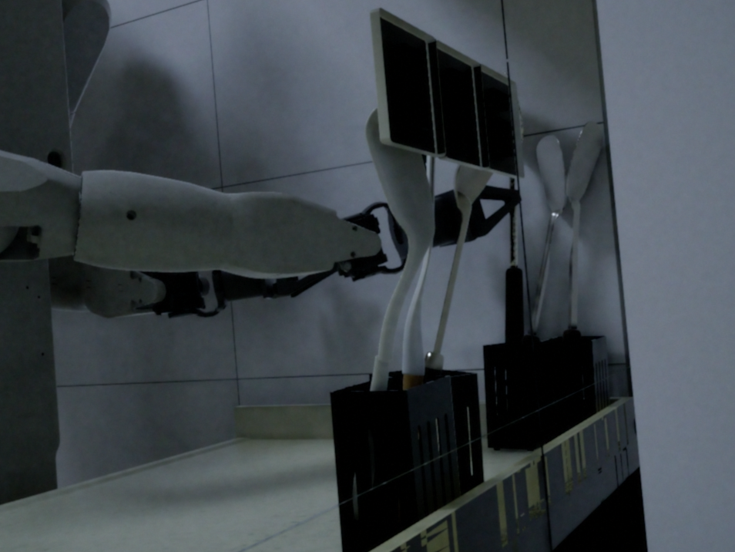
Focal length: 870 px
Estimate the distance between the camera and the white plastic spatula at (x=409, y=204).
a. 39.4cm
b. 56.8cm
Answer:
b
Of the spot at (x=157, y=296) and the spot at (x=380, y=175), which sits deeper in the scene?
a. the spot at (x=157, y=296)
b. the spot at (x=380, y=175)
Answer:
a
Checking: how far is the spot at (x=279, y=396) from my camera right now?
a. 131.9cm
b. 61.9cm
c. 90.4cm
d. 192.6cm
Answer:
a
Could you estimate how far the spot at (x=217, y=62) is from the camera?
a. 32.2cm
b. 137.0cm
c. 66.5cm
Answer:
b
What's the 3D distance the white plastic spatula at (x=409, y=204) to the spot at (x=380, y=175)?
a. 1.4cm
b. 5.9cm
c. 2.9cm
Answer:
c
